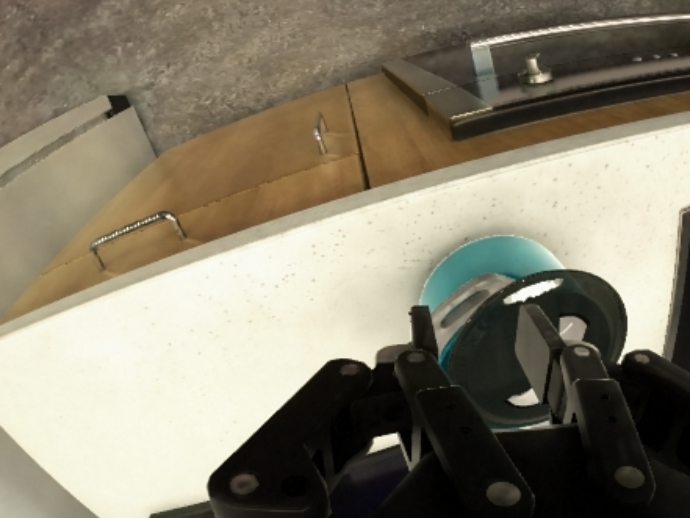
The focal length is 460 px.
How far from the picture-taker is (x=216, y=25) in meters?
0.98

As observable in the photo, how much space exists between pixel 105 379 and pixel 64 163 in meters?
0.57

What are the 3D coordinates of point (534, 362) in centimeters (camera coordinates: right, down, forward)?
(6.4, 3.5, 14.3)

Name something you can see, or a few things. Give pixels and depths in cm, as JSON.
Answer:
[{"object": "oven door", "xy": [459, 72], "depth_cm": 56.6}]

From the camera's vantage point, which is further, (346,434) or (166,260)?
(166,260)

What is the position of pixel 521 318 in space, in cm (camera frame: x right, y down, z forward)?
(6.6, 2.2, 16.0)

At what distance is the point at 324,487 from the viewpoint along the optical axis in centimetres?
7.9

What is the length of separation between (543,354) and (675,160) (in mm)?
244

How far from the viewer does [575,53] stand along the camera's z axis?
1.693 feet

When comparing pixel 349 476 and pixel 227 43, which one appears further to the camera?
pixel 227 43

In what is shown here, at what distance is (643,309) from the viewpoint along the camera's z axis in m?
0.33

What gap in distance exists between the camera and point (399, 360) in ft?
0.40

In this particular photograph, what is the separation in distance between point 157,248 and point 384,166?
0.747 feet

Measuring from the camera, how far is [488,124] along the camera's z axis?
39.2 cm

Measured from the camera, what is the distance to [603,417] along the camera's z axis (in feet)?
0.27

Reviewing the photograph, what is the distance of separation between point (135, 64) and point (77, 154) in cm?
37.1

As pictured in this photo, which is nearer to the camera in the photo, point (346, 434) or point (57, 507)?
point (346, 434)

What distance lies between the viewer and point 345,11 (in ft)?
3.21
